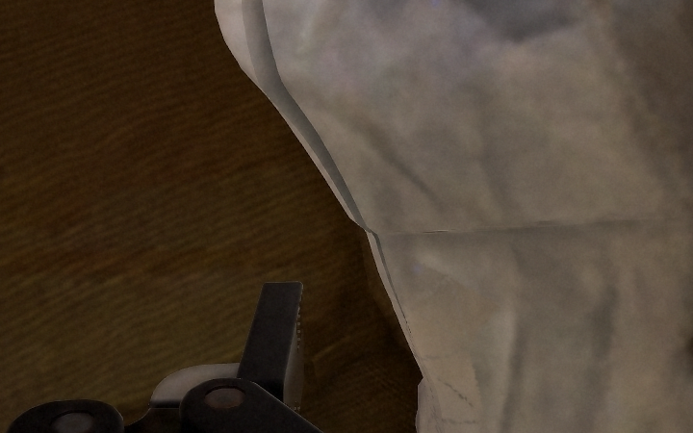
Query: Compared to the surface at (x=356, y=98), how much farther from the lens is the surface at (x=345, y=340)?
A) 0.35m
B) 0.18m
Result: B) 0.18m
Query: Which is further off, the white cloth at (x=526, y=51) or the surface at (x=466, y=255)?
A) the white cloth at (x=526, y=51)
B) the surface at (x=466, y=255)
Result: B) the surface at (x=466, y=255)
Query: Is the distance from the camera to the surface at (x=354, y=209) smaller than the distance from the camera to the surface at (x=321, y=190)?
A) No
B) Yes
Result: B) Yes
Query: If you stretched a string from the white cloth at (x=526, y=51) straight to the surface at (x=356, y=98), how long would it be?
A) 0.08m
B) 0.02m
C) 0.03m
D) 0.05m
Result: C) 0.03m
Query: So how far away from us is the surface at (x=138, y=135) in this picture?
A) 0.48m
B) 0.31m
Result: B) 0.31m
